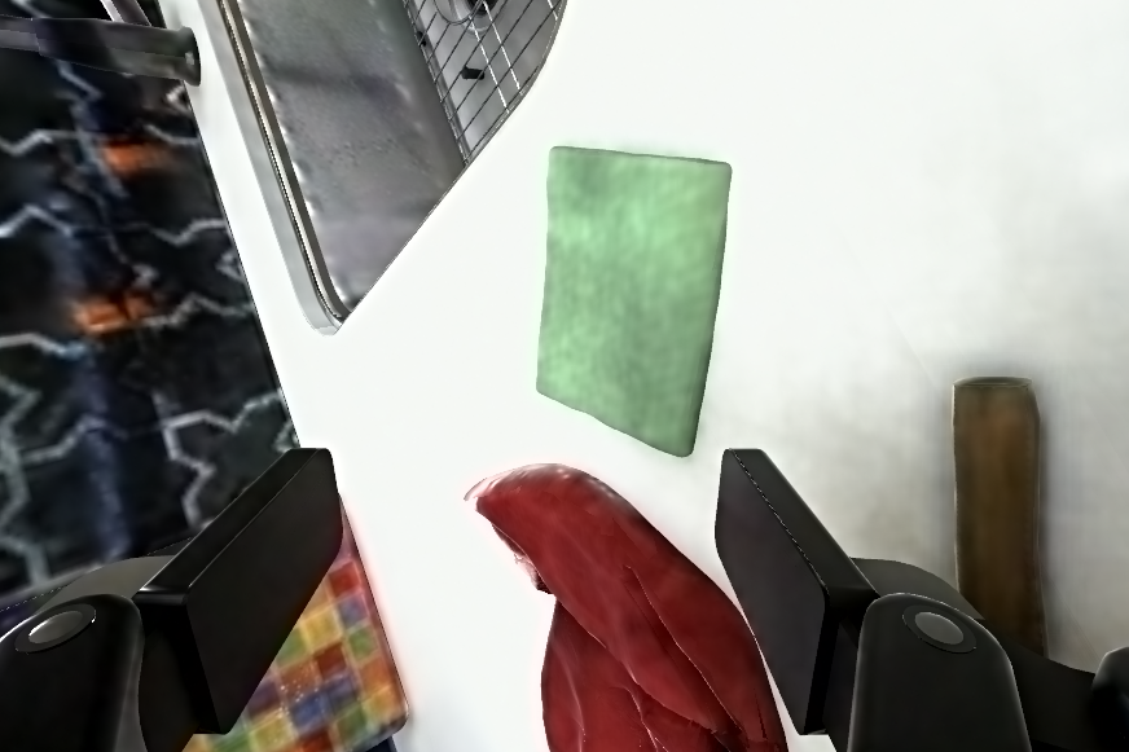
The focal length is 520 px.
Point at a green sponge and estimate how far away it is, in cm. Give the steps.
Position in the image: (624, 234)
Edge pixels: (615, 429), (641, 154)
Apparent size = sqrt((641 - 615)^2 + (429 - 154)^2) = 276 px
True size ≈ 10.1 cm
Depth = focal length * true size / apparent size = 520 * 10.1 / 276 = 19.0 cm
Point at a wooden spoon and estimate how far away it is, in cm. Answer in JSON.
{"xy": [1013, 462], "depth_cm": 11.3}
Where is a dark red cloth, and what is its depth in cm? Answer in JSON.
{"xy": [682, 654], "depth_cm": 19.0}
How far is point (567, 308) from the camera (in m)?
0.209
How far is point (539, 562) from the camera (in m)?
0.245
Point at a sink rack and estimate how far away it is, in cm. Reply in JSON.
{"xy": [470, 71], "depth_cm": 58.7}
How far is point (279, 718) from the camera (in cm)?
43.9
